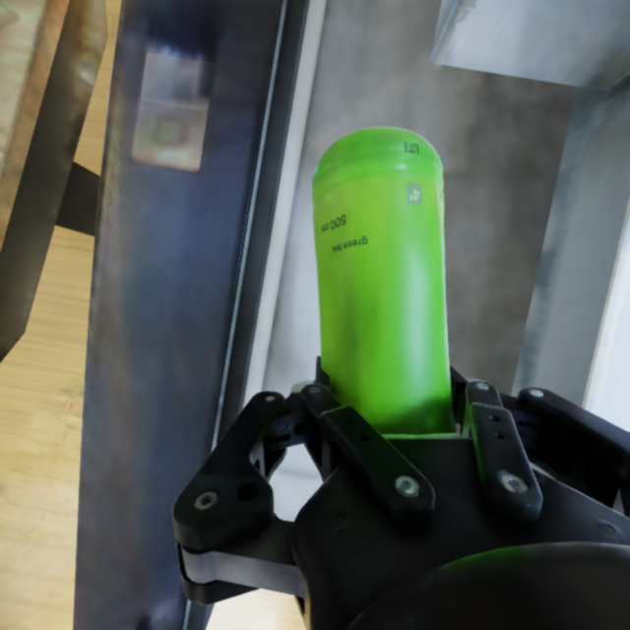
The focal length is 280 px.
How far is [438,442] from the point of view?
0.294 ft

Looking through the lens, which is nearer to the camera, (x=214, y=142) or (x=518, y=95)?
(x=214, y=142)

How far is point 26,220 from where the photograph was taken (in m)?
0.356

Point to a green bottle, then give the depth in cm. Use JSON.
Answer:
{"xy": [396, 339], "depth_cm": 11.3}

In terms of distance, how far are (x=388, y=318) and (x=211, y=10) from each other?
23.3 centimetres

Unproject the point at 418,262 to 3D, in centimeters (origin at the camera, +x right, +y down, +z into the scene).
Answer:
(4.3, -2.2, 11.3)

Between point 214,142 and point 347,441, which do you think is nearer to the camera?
point 347,441

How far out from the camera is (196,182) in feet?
0.608

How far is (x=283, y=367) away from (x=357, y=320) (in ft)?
0.871

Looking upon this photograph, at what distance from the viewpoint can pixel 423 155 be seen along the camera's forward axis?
11.6cm

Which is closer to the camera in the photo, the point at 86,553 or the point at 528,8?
the point at 528,8

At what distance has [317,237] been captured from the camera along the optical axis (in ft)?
0.458

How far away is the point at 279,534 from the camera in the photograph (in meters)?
0.067

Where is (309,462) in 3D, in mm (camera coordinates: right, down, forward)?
(-7, 198, 371)

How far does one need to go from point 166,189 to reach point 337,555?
0.214 m

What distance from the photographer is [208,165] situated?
0.606 feet

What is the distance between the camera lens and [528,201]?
348mm

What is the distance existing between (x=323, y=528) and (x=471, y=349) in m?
0.359
